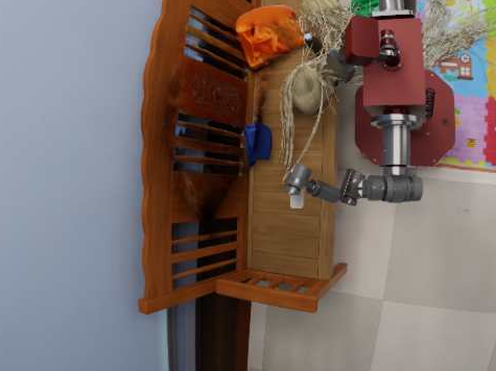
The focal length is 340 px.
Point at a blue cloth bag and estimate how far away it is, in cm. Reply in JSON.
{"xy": [259, 142], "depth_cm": 181.4}
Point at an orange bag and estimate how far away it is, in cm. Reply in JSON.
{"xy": [256, 35], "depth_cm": 174.6}
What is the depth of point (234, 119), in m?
1.761
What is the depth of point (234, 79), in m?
1.748
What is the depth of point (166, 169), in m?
1.350
